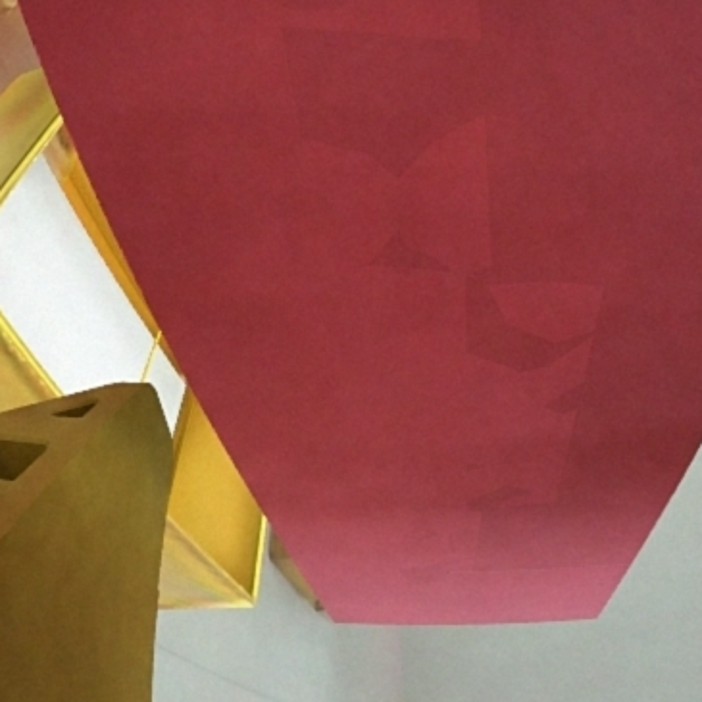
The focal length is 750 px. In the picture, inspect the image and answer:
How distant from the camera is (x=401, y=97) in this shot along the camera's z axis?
0.142 ft

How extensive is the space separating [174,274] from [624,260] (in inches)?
1.40

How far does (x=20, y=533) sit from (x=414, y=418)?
4.0cm

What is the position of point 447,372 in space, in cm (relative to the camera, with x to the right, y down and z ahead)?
(0.9, 0.2, 6.8)

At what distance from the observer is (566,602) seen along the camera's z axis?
131 mm

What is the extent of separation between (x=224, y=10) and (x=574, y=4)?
0.066ft

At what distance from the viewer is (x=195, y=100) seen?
0.04 metres

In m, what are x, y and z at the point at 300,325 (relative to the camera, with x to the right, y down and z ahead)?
(-0.004, -0.002, 0.063)

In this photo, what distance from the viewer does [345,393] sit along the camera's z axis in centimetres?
7.2

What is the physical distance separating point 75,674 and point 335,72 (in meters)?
0.07

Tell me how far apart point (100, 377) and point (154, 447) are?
19.8 centimetres

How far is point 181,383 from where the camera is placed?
0.35 m

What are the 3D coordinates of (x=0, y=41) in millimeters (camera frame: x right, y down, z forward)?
(-412, -332, 738)

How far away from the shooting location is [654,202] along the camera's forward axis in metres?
0.05

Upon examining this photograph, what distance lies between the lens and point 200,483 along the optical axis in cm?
31.7

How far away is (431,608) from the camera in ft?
0.45

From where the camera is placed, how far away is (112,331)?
0.30m
